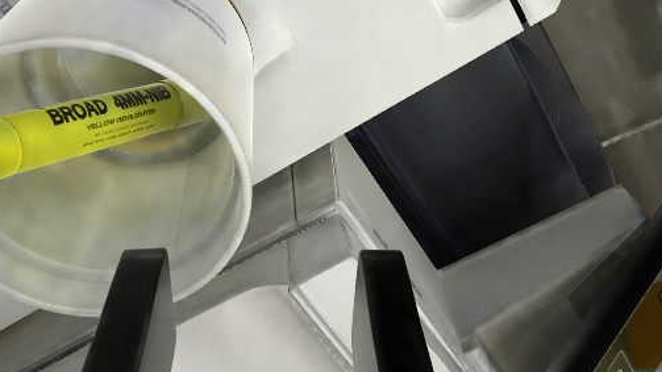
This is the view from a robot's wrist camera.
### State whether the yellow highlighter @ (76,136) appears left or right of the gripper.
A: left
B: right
A

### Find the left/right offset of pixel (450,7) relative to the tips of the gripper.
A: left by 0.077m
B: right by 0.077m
B

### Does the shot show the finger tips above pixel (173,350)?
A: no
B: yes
B

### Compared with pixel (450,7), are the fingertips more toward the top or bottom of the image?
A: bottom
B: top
A

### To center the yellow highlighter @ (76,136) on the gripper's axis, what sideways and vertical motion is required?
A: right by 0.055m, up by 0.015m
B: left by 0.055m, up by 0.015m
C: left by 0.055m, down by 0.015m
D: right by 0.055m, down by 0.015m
C

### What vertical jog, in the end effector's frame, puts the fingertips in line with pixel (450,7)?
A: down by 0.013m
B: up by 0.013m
A

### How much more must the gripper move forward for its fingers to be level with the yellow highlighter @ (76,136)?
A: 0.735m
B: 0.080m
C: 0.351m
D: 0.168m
B

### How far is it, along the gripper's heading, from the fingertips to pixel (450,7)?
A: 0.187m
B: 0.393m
A

